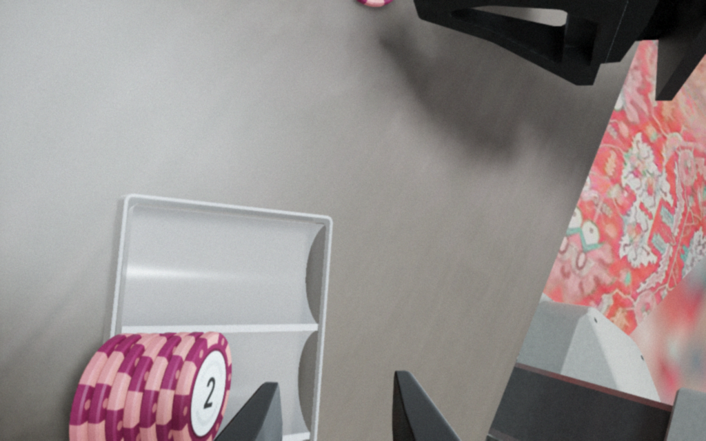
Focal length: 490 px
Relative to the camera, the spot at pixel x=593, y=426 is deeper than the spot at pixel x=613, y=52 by 19 inches.
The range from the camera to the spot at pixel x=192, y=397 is 6 inches.
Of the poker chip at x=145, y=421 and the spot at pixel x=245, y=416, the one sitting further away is the poker chip at x=145, y=421.
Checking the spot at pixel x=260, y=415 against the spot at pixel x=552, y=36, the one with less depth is the spot at pixel x=260, y=415.
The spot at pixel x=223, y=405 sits 7 inches from the camera.
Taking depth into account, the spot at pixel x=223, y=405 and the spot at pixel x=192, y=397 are 1 inch apart.
